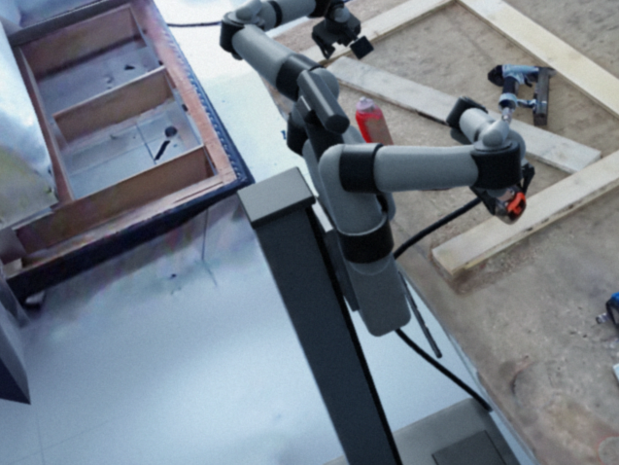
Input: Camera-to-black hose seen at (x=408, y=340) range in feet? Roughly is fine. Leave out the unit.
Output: 9
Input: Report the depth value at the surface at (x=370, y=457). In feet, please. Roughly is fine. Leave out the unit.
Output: 8
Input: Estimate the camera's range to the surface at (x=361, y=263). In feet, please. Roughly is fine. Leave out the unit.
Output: 7
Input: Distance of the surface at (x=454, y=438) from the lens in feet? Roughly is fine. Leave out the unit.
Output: 10
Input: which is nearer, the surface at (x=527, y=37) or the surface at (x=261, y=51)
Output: surface at (x=261, y=51)
